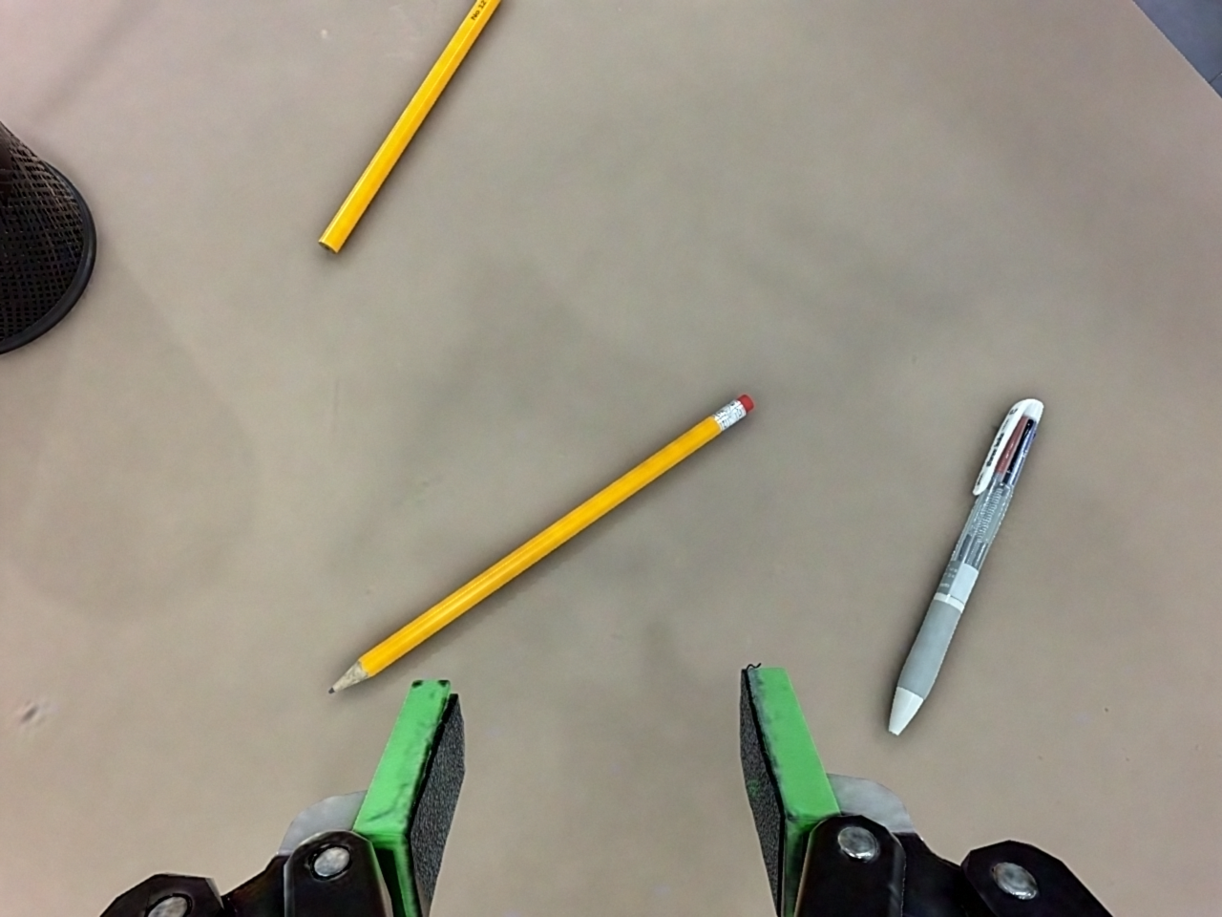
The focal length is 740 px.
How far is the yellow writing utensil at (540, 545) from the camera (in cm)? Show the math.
True size ≈ 18.1 cm
Opposite edges: (329, 692), (751, 400)
Size in the image = √((751 - 329)² + (692 - 400)²) = 513 px
Depth = focal length × true size / size in the image = 740 × 18.1 / 513 = 26.1 cm
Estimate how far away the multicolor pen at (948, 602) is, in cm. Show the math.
True size ≈ 14.2 cm
Opposite edges: (896, 735), (1029, 399)
Size in the image = √((1029 - 896)² + (735 - 399)²) = 361 px
Depth = focal length × true size / size in the image = 740 × 14.2 / 361 = 29.1 cm
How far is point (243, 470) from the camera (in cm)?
26.1
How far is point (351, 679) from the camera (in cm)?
24.5
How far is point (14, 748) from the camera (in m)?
0.235
